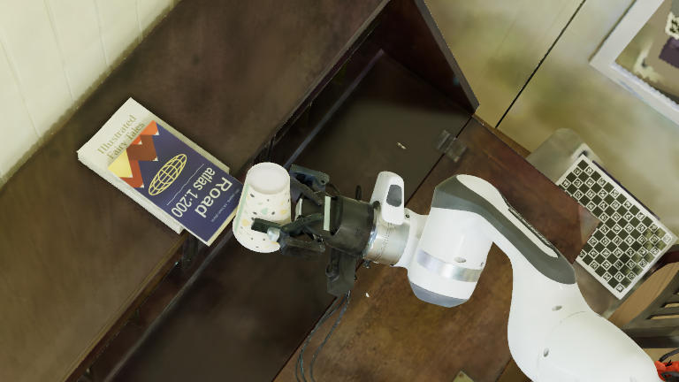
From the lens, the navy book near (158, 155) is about 1.49 meters away.
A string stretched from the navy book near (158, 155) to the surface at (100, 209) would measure 0.12 meters.
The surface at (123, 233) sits 1.49 meters from the camera.
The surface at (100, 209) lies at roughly 1.50 meters from the camera.
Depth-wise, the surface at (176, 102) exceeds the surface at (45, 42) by 0.21 meters.
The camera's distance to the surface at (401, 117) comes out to 1.91 meters.
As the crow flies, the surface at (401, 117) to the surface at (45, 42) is 0.77 meters.
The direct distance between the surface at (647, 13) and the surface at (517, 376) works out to 1.04 meters.
